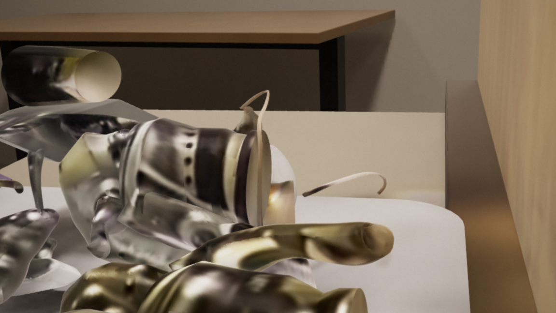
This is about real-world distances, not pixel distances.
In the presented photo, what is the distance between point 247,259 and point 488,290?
0.212 meters

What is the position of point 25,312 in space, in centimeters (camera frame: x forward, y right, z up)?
(33.7, -12.5, -7.7)

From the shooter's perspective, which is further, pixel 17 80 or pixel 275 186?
pixel 17 80

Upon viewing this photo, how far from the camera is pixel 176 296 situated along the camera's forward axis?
156 millimetres

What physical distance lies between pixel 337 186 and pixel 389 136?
20.5cm

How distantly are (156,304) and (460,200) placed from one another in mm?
356

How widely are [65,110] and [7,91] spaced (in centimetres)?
4.6

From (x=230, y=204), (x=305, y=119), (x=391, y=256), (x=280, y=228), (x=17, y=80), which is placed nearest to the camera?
(x=280, y=228)

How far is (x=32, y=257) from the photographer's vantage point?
22.6 centimetres

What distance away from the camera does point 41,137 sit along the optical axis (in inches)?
14.53

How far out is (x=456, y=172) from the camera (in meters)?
0.538

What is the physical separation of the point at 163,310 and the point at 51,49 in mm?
245

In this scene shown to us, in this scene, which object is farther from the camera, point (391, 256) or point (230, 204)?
point (391, 256)

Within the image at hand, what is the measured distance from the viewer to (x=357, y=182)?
0.669 meters

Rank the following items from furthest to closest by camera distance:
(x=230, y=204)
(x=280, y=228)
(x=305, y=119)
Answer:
(x=305, y=119) → (x=230, y=204) → (x=280, y=228)

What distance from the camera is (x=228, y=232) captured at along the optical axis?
23.6 cm

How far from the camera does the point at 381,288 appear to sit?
34.6 cm

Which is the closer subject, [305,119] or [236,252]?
[236,252]

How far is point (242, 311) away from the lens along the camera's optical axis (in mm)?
157

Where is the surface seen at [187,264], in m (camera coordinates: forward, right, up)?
(0.178, -0.024, -0.028)

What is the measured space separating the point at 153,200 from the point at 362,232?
102 mm

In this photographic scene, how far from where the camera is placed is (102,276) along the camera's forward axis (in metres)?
0.179

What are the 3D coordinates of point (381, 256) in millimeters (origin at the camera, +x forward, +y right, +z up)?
(161, 25, -24)
